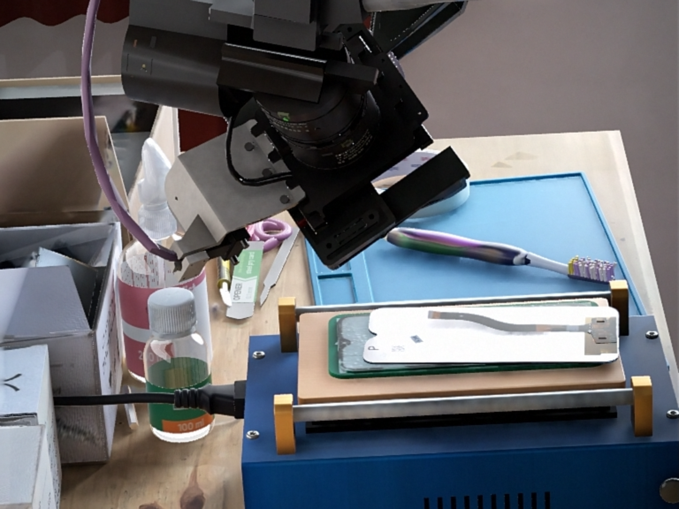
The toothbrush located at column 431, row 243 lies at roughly 187 centimetres from the camera.
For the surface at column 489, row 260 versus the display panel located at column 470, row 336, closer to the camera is the display panel located at column 470, row 336.
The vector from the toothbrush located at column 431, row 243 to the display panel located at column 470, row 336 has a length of 38 centimetres.
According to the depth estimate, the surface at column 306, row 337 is 152 centimetres from the camera.
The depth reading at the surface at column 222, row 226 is 140 centimetres.
